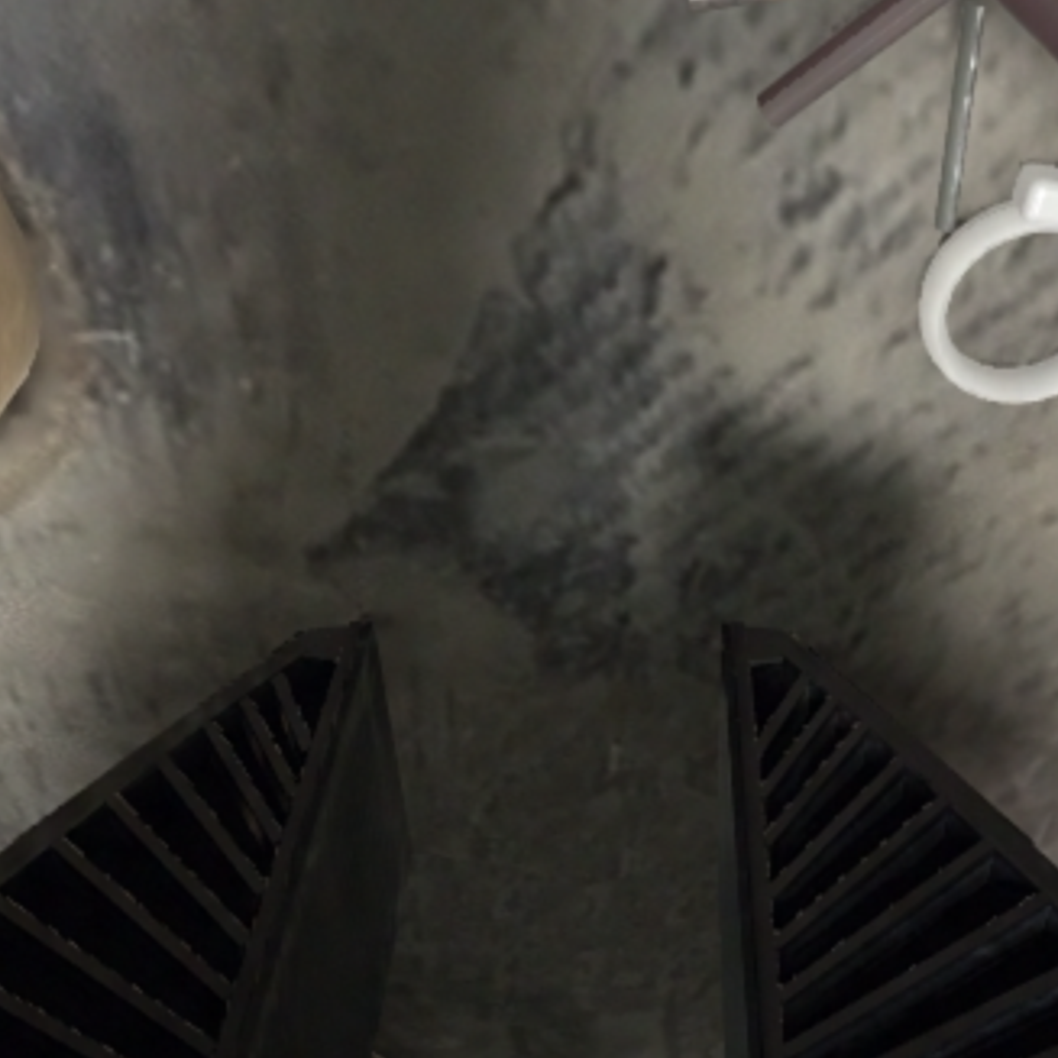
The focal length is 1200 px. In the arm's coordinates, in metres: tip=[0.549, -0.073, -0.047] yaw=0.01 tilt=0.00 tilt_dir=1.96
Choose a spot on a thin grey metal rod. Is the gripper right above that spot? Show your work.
Thin grey metal rod: pixel (965, 50)
Where the gripper would land: (639, 406)
Error right in the picture ≈ 0.030 m
Error up in the picture ≈ 0.039 m
Picture right, in the arm's axes = (cos(yaw), sin(yaw)) = (cos(0.01), sin(0.01)) = (1.000, 0.010)
Picture up, in the arm's axes = (-sin(yaw), cos(yaw)) = (-0.010, 1.000)
Move = error right * picture right + error up * picture up = 0.030 * (1.000, 0.010) + 0.039 * (-0.010, 1.000) = (0.030, 0.039) m
New position = tip + move = (0.549, -0.073) + (0.030, 0.039) = (0.579, -0.034) m
Distance to move = sqrt(0.030^2 + 0.039^2) = 0.049 m
Lined up (within 0.02 m)? 0.049 >= 0.02, so no
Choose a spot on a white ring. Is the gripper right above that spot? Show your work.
White ring: pixel (1027, 211)
Where the gripper would land: (639, 406)
Error right in the picture ≈ 0.037 m
Error up in the picture ≈ 0.026 m
Picture right, in the arm's axes = (cos(yaw), sin(yaw)) = (cos(0.01), sin(0.01)) = (1.000, 0.010)
Picture up, in the arm's axes = (-sin(yaw), cos(yaw)) = (-0.010, 1.000)
Move = error right * picture right + error up * picture up = 0.037 * (1.000, 0.010) + 0.026 * (-0.010, 1.000) = (0.037, 0.026) m
New position = tip + move = (0.549, -0.073) + (0.037, 0.026) = (0.586, -0.047) m
Distance to move = sqrt(0.037^2 + 0.026^2) = 0.045 m
Lined up (within 0.02 m)? 0.045 >= 0.02, so no
